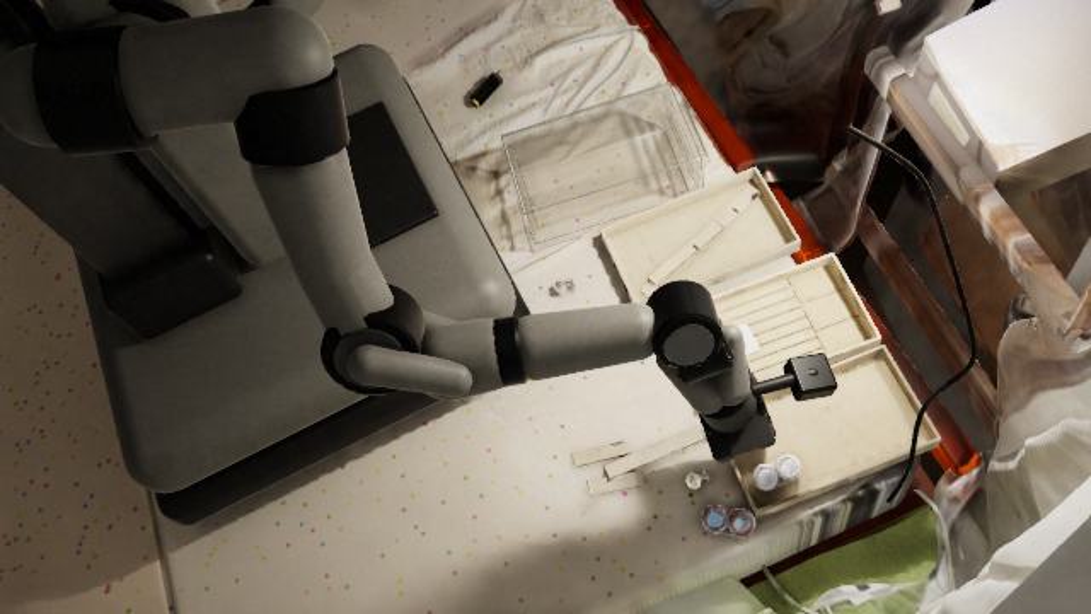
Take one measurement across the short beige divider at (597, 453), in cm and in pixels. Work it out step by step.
True size ~ 6.8 cm
Endpoints: (572, 460), (628, 446)
Apparent size = sqrt((628 - 572)**2 + (460 - 446)**2) = 58 px
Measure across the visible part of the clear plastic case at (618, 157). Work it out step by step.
True size ~ 23.9 cm
Endpoints: (516, 190), (691, 134)
Apparent size = sqrt((691 - 516)**2 + (190 - 134)**2) = 184 px
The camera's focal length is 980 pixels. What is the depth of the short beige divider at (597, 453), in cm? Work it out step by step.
Depth = focal length * true size / apparent size = 980 * 6.8 / 58 = 114.9 cm
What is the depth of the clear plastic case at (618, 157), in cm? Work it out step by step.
Depth = focal length * true size / apparent size = 980 * 23.9 / 184 = 127.3 cm
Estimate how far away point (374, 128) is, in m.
1.209
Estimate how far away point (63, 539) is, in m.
1.245
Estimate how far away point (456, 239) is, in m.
1.117
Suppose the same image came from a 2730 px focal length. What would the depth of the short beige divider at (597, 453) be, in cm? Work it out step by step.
Depth = focal length * true size / apparent size = 2730 * 6.8 / 58 = 320.1 cm
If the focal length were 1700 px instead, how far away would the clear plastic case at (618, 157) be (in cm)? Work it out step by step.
Depth = focal length * true size / apparent size = 1700 * 23.9 / 184 = 220.8 cm
